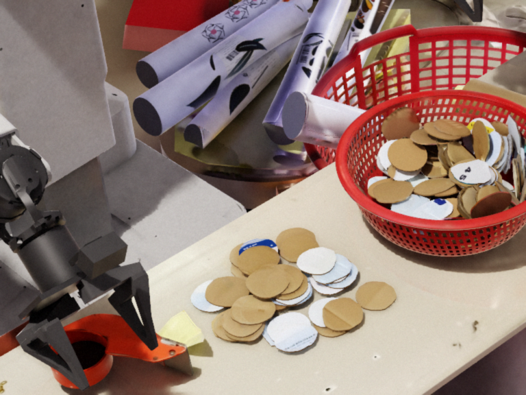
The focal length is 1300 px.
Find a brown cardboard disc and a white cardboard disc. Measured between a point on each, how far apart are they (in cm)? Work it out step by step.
Brown cardboard disc: pixel (380, 298), depth ≈ 164.2 cm
White cardboard disc: pixel (296, 341), depth ≈ 159.1 cm
Gap in the image plane ≈ 11.7 cm
Depth gap = 164.2 - 159.1 = 5.1 cm
Straight-line distance = √(gap in the image plane² + depth gap²) = √(11.7² + 5.1²) = 12.8 cm
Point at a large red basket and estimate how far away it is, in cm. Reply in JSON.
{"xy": [329, 76], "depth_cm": 218.7}
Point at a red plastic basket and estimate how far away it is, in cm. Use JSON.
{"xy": [353, 193], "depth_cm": 165.6}
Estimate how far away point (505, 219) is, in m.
1.593
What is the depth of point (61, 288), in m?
1.287
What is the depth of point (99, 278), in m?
1.313
